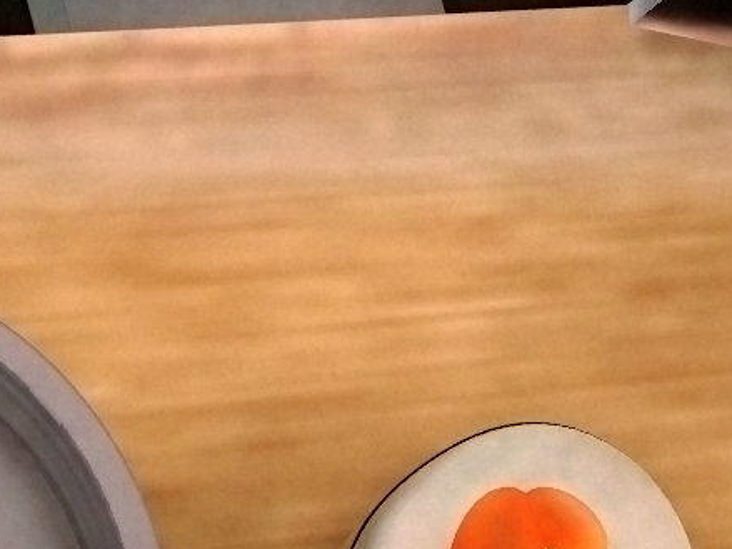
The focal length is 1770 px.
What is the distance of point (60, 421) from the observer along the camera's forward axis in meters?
0.147

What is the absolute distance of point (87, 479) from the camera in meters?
0.147

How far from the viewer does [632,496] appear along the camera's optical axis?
184 millimetres

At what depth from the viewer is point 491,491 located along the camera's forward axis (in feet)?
0.594

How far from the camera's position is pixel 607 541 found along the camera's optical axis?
0.181 meters

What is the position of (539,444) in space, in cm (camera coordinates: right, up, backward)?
(1.8, -1.8, -18.5)

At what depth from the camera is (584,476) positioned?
18.3 cm

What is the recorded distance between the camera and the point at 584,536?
18.1 cm

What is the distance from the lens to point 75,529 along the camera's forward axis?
152 mm

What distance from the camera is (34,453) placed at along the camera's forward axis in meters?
0.153
